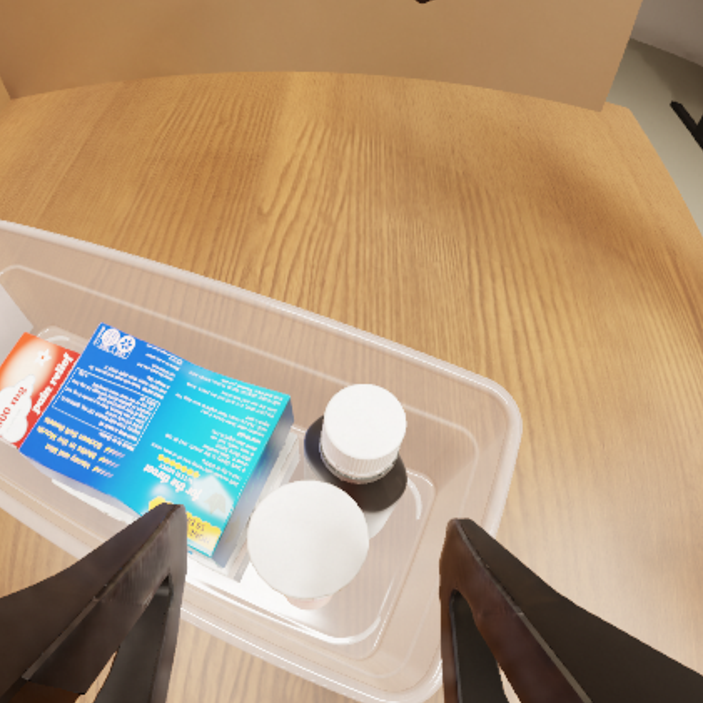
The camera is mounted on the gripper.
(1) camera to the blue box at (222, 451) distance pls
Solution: 20.6 cm
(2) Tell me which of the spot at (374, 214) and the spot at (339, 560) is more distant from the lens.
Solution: The spot at (374, 214)
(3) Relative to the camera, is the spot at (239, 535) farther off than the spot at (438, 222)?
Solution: No
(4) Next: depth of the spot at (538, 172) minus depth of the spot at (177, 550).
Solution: 36.0 cm
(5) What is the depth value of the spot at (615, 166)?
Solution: 47.4 cm
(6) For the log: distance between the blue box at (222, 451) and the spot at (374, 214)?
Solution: 25.1 cm
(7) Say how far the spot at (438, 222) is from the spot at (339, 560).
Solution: 32.1 cm
